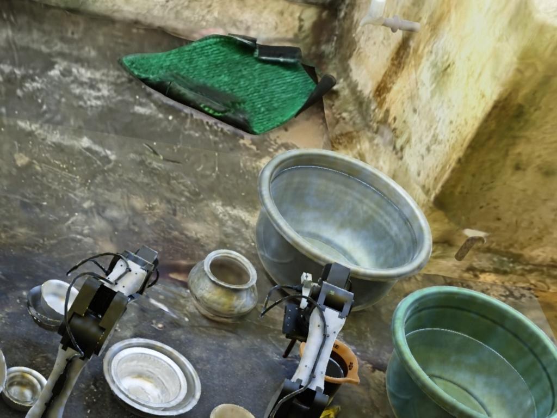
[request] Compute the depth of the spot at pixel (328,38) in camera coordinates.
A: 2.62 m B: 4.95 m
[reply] B
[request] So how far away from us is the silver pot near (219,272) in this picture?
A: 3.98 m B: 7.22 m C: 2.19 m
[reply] A
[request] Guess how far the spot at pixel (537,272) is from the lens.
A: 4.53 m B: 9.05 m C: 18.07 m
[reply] A
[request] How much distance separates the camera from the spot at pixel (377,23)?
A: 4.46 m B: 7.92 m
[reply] A
